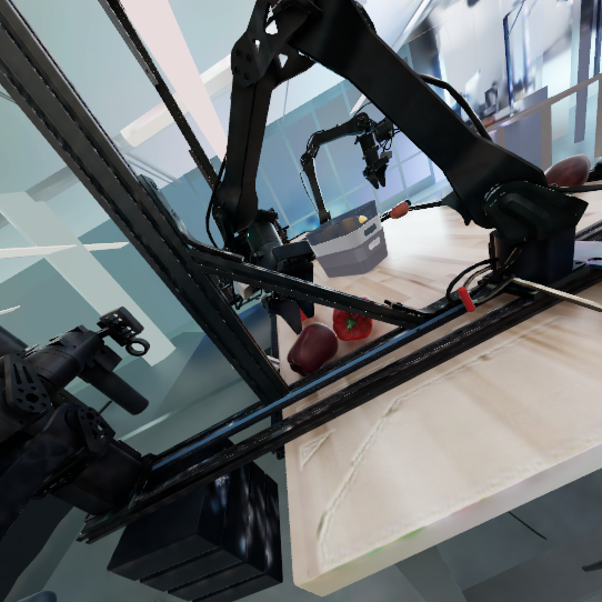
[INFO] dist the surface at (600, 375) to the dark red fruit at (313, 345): 26.2 centimeters
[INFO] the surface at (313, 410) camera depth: 24.2 centimeters
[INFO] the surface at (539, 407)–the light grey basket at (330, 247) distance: 52.9 centimeters
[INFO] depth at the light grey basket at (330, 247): 62.2 centimeters
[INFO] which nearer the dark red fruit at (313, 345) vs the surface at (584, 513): the dark red fruit at (313, 345)
